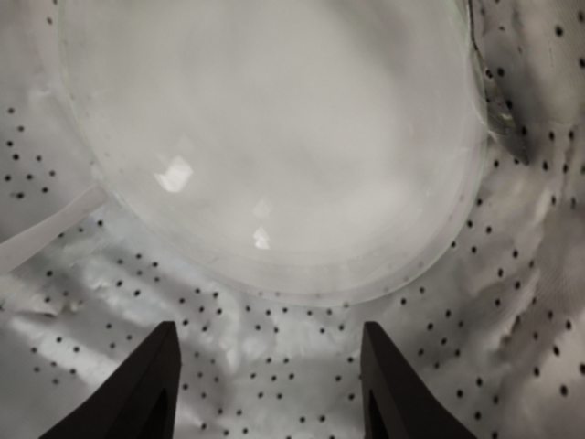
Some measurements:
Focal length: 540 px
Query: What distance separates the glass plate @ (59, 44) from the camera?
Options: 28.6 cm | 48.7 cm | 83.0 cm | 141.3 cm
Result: 28.6 cm
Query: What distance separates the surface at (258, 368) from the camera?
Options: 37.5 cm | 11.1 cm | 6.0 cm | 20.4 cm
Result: 37.5 cm
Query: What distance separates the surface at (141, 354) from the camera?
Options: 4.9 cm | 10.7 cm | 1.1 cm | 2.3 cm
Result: 10.7 cm
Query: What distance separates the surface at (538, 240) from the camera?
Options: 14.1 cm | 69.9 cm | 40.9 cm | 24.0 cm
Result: 24.0 cm
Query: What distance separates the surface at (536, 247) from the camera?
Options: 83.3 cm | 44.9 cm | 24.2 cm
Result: 24.2 cm
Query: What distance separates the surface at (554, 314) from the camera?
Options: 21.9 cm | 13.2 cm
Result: 21.9 cm
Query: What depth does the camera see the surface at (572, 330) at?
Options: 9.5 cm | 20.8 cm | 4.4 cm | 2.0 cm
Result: 20.8 cm
